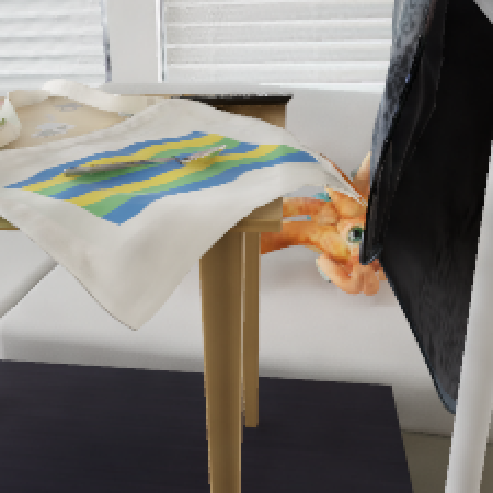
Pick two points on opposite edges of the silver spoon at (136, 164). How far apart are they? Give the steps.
True span: about 14.4 cm
Opposite edges: (65, 175), (218, 153)
Span in pixels = sqrt((218 - 65)^2 + (175 - 153)^2) = 155 px
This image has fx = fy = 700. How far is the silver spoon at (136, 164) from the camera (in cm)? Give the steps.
Depth = focal length * true span / span in pixels = 700 * 14.4 / 155 = 65.0 cm
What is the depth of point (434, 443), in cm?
130.8
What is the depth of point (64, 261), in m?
0.529
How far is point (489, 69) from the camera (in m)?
0.923
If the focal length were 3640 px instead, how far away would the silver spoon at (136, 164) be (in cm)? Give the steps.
Depth = focal length * true span / span in pixels = 3640 * 14.4 / 155 = 338.2 cm
